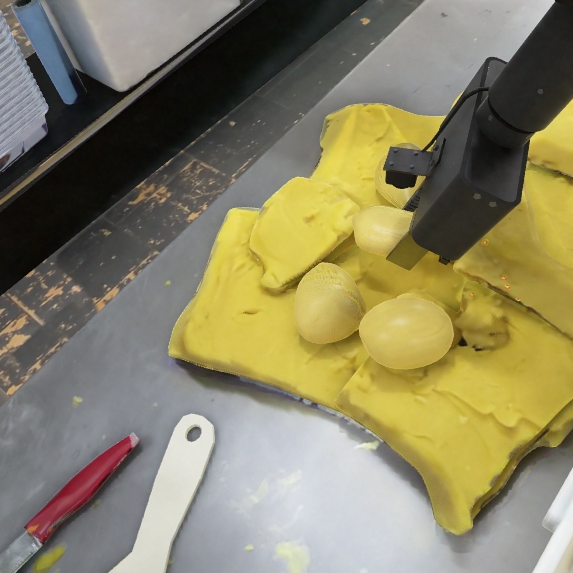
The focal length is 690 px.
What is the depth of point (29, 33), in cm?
161.8
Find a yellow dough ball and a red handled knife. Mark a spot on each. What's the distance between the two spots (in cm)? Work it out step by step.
Yellow dough ball: pixel (431, 330), depth ≈ 51.6 cm
Red handled knife: pixel (35, 532), depth ≈ 55.0 cm
Difference across the image ≈ 34.9 cm
Depth difference = 55.0 − 51.6 = 3.4 cm
Total distance = √(difference across the image² + depth difference²) = √(34.9² + 3.4²) = 35.1 cm
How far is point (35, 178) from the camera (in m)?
1.66
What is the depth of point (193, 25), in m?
1.81
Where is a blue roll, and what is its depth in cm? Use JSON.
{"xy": [58, 68], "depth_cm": 168.8}
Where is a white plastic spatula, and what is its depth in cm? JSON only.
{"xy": [180, 479], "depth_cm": 56.4}
